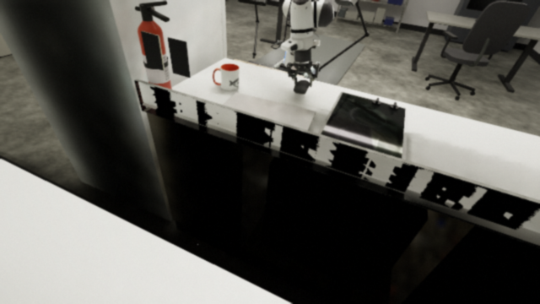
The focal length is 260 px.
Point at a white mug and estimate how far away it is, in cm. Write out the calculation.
Pixel: (232, 83)
Edge pixels: (226, 64), (226, 90)
Apparent size = 90 - 64 = 26 px
Physical size ≈ 12.3 cm
Distance = focal length × physical size / apparent size = 260 × 12.3 / 26 = 123.0 cm
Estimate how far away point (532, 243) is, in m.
0.711
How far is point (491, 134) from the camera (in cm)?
108.7
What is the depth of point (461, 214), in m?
0.734
